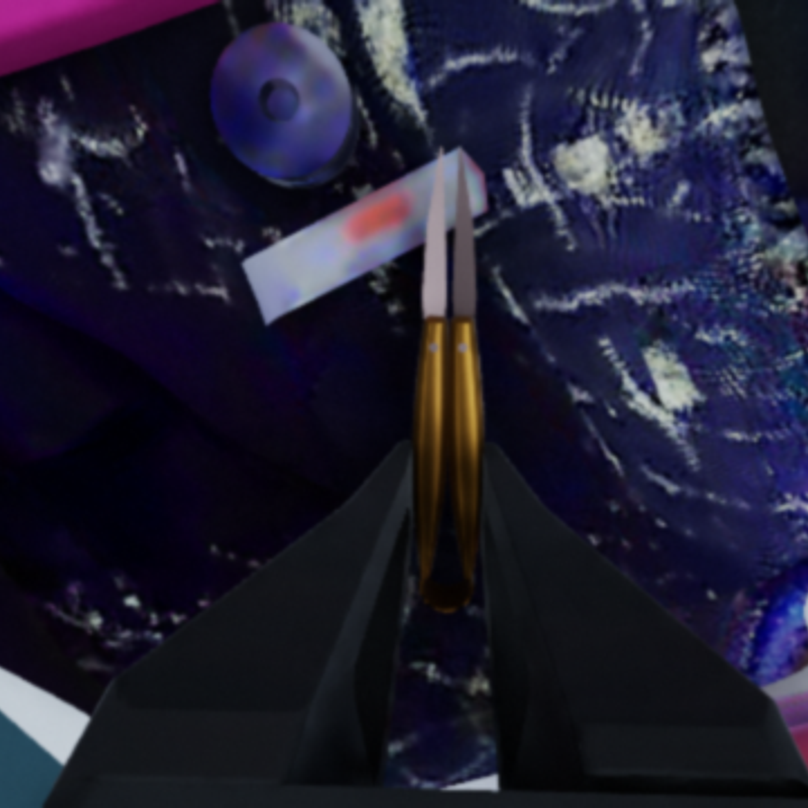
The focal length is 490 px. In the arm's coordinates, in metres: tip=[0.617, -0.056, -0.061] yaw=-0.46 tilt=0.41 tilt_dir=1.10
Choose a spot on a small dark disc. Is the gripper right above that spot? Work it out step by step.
Small dark disc: at (288, 135)
Going straight down, the gripper lands at: (448, 449)
Offset right in the image ≈ -0.032 m
Offset up in the image ≈ 0.069 m
Image right, in the arm's axes = (cos(yaw), sin(yaw)) = (cos(-0.46), sin(-0.46)) = (0.896, -0.444)
Image up, in the arm's axes = (-sin(yaw), cos(yaw)) = (0.444, 0.896)
Move = offset right * image right + offset up * image up = -0.032 * (0.896, -0.444) + 0.069 * (0.444, 0.896) = (0.002, 0.076) m
New position = tip + move = (0.617, -0.056) + (0.002, 0.076) = (0.619, 0.020) m
Distance to move = sqrt(0.002^2 + 0.076^2) = 0.076 m
Lined up (within 0.02 m)? 0.076 >= 0.02, so no
